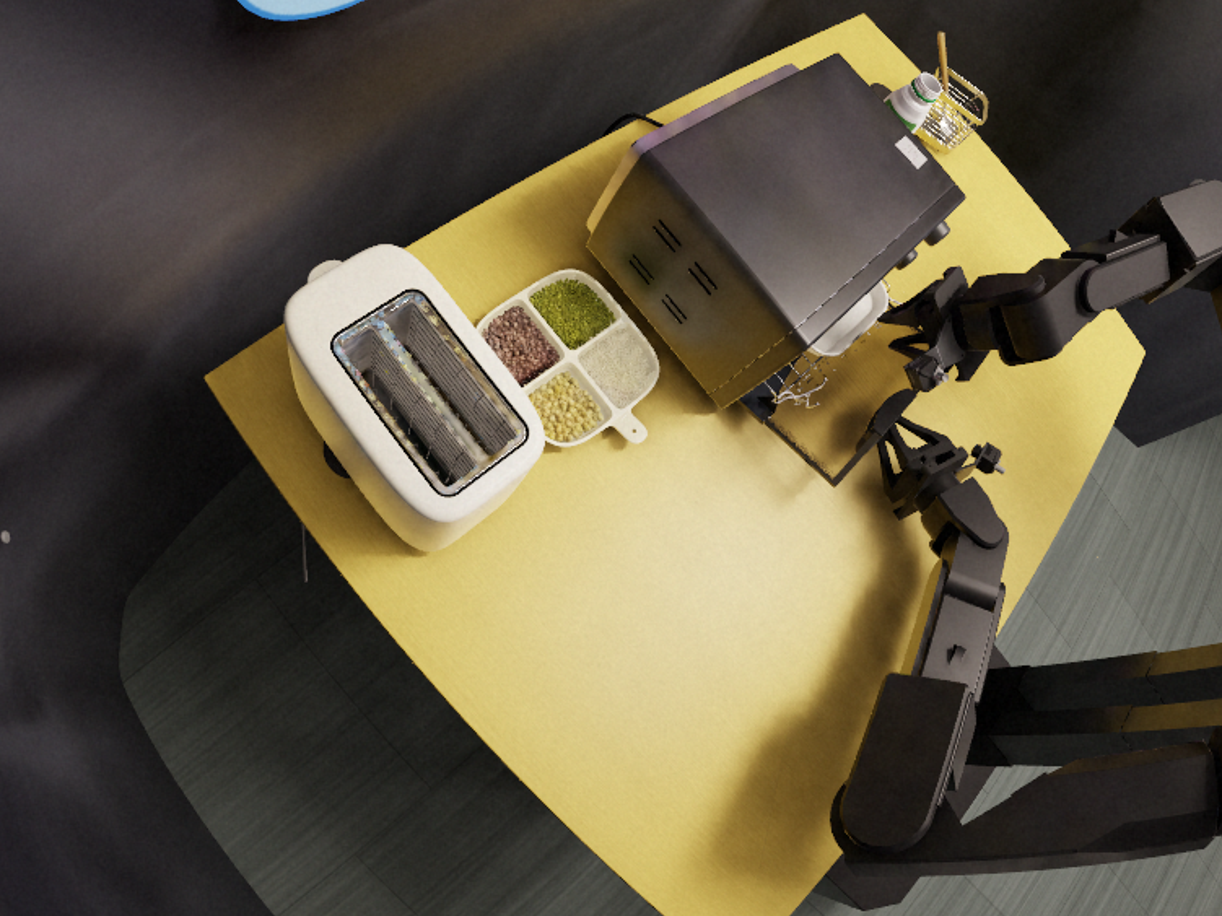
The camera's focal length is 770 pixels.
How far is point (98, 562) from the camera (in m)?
0.916
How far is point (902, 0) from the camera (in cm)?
153.1
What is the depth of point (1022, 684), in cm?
101.9
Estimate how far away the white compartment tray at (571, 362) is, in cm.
79.9
